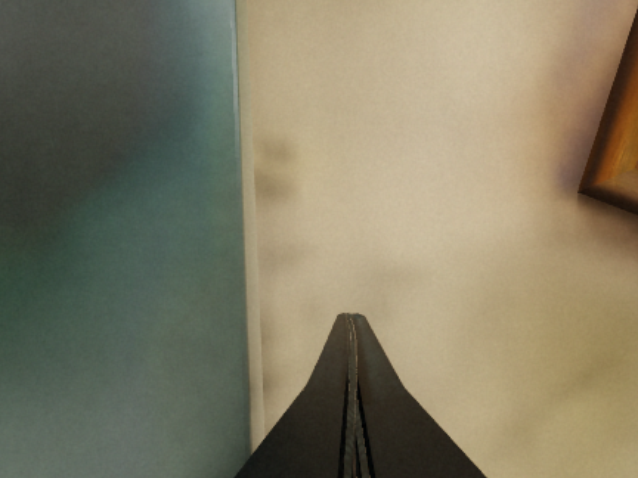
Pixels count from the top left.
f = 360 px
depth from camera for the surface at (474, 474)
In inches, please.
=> ~1.7 in
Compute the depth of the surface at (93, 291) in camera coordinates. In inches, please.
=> ~2.8 in
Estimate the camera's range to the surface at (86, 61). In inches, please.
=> ~3.0 in
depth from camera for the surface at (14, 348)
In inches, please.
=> ~2.8 in
